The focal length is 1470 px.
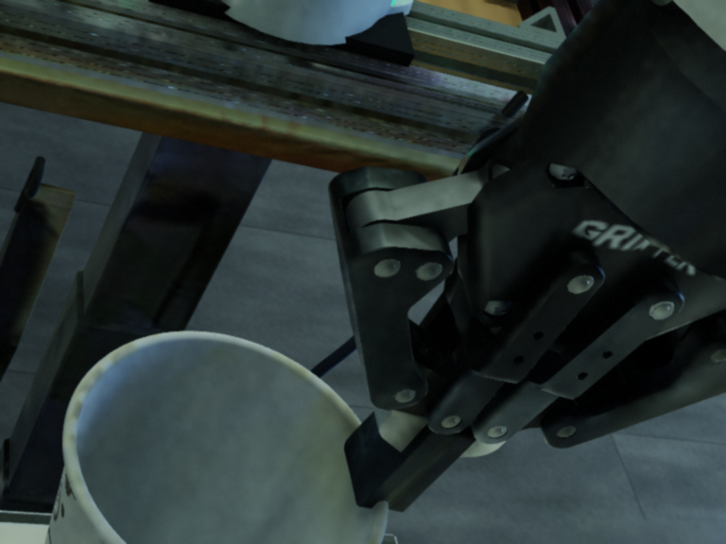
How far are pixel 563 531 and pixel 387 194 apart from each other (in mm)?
1576

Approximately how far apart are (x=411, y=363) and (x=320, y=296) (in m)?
1.629

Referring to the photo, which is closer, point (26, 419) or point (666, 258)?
point (666, 258)

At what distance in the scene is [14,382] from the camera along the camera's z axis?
1659 millimetres

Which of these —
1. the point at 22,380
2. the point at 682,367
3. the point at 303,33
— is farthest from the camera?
the point at 22,380

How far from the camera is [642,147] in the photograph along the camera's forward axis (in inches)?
11.58

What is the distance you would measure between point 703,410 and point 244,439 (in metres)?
1.788

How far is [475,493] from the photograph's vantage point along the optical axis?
5.993 feet

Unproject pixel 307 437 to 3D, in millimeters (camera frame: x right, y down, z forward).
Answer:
(-16, 47, 419)

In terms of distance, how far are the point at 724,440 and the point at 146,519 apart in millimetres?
1756

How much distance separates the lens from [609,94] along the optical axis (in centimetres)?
29.8

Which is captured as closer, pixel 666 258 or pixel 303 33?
pixel 666 258

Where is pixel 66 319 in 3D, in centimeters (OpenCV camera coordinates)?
(-21.1, 3.4, 104.3)

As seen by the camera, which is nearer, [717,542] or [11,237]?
[11,237]

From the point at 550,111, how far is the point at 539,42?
28.39 inches

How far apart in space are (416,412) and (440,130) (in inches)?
22.96

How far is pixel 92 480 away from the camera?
42.5 cm

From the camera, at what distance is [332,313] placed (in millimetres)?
1956

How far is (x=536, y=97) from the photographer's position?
1.045 feet

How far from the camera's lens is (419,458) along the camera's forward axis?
1.244ft

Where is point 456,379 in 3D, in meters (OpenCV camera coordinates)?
(0.023, 0.026, 0.355)

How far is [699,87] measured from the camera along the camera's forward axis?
284 mm

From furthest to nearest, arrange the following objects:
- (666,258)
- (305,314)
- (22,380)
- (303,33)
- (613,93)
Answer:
(305,314)
(22,380)
(303,33)
(666,258)
(613,93)
